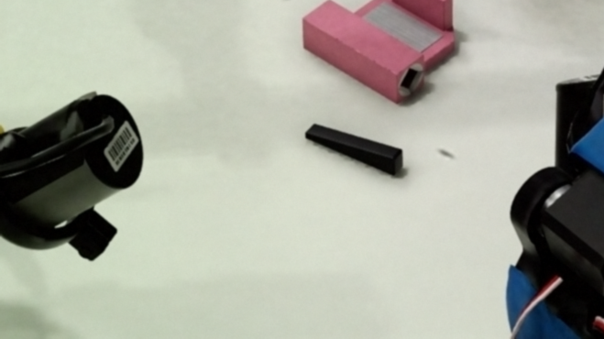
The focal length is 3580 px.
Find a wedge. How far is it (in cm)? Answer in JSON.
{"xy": [389, 155], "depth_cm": 144.9}
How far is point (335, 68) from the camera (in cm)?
150.5
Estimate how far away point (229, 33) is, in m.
1.521
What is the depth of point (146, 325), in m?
1.391
